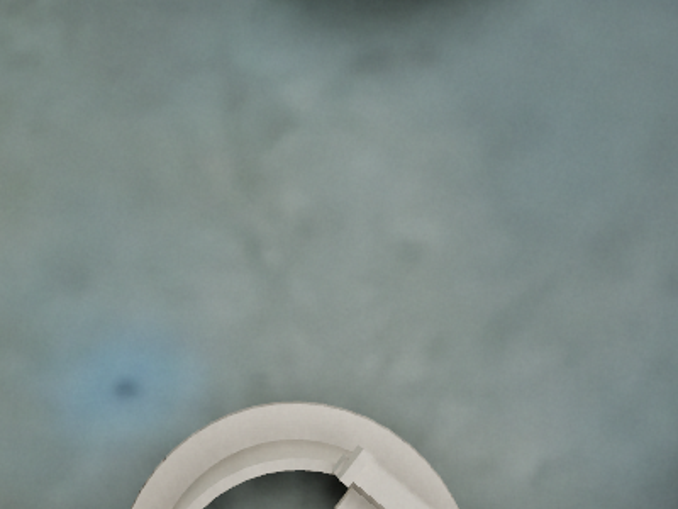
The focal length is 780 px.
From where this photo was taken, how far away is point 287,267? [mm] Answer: 141
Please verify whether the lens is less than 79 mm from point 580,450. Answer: no
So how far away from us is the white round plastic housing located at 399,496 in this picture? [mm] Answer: 111
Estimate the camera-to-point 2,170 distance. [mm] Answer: 139
